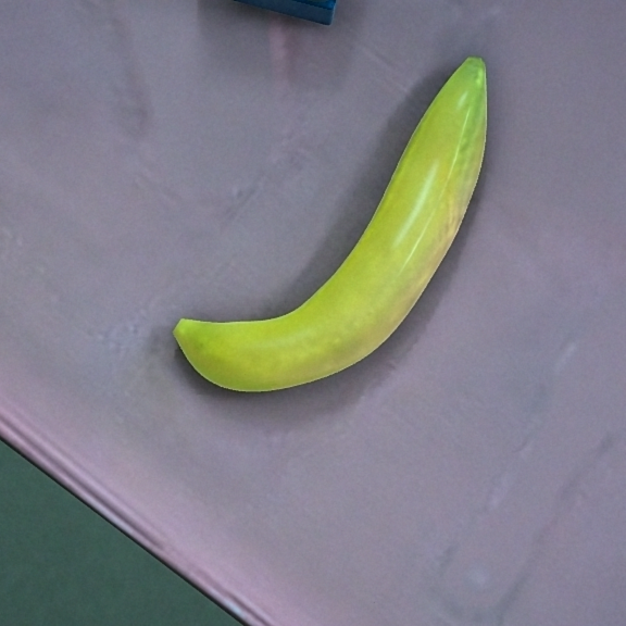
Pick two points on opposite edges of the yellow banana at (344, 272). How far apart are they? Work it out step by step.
Actual size ≈ 16.3 cm
Opposite edges: (220, 386), (484, 146)
Apparent size = √((484 - 220)² + (386 - 146)²) = 357 px
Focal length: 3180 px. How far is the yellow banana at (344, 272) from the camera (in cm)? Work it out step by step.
Distance = focal length · actual size / apparent size = 3180 · 16.3 / 357 = 145.2 cm
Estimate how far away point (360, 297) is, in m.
1.423
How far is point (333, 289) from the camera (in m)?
1.428
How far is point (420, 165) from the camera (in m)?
1.437
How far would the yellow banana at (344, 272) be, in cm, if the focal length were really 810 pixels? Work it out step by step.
Distance = focal length · actual size / apparent size = 810 · 16.3 / 357 = 37.0 cm
